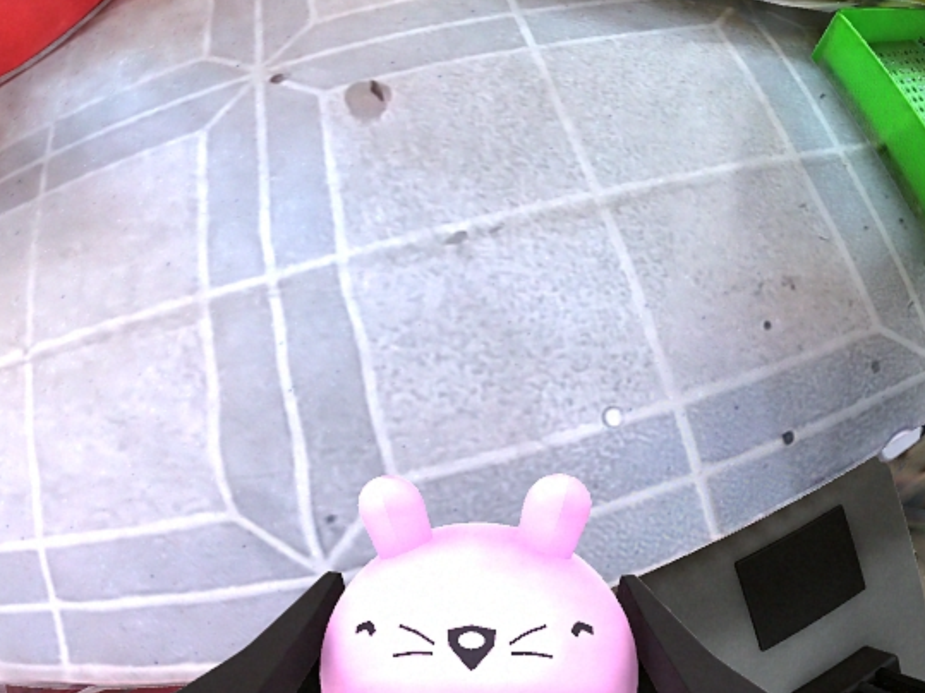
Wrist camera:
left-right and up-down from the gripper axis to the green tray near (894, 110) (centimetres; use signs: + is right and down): 20.3, -11.3
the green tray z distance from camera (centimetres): 21.0
